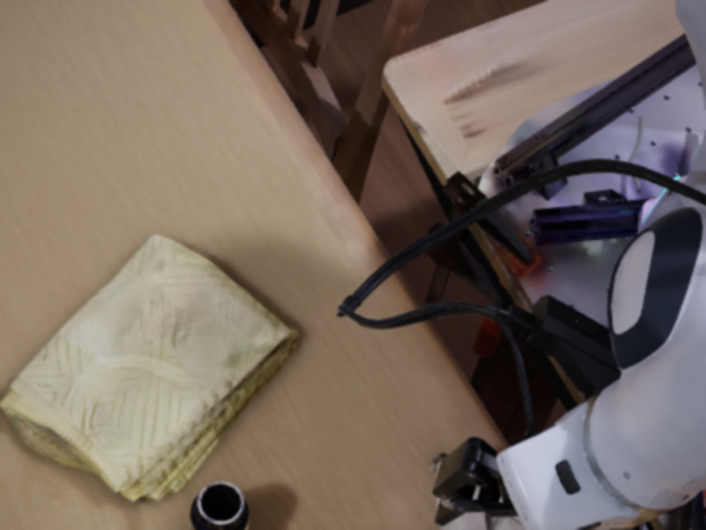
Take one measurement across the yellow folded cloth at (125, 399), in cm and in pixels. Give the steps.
True size: about 21.0 cm
Edge pixels: (70, 467), (227, 276)
Apparent size = sqrt((227 - 70)^2 + (467 - 276)^2) = 247 px
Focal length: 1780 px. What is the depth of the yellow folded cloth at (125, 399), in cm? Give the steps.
Depth = focal length * true size / apparent size = 1780 * 21.0 / 247 = 151.3 cm
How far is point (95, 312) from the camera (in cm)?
151.3
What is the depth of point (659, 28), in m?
1.764
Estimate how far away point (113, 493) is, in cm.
146.5
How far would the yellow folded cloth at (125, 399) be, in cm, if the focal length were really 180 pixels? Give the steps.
Depth = focal length * true size / apparent size = 180 * 21.0 / 247 = 15.3 cm
